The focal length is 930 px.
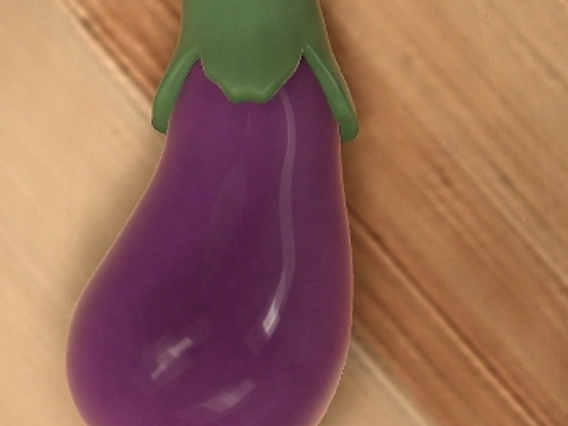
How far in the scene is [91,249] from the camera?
143mm

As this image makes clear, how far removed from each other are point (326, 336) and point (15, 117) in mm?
60

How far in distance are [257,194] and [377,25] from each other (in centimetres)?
3.7

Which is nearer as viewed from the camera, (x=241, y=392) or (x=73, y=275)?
(x=241, y=392)

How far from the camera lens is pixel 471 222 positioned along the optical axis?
0.143 m

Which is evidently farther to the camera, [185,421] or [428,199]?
[428,199]

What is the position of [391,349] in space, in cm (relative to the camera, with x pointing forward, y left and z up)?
(14.1, -1.6, -2.1)

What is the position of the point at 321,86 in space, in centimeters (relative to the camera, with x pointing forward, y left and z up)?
(13.7, -0.6, 1.9)

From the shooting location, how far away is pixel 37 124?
145 millimetres

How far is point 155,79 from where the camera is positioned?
145 mm

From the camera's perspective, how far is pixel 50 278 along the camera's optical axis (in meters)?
0.143

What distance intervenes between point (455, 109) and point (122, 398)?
0.066m

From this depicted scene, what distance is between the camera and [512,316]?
0.141 m

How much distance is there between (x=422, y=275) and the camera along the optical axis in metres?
0.142

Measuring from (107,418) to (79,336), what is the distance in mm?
12

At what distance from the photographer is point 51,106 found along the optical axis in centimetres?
14.5
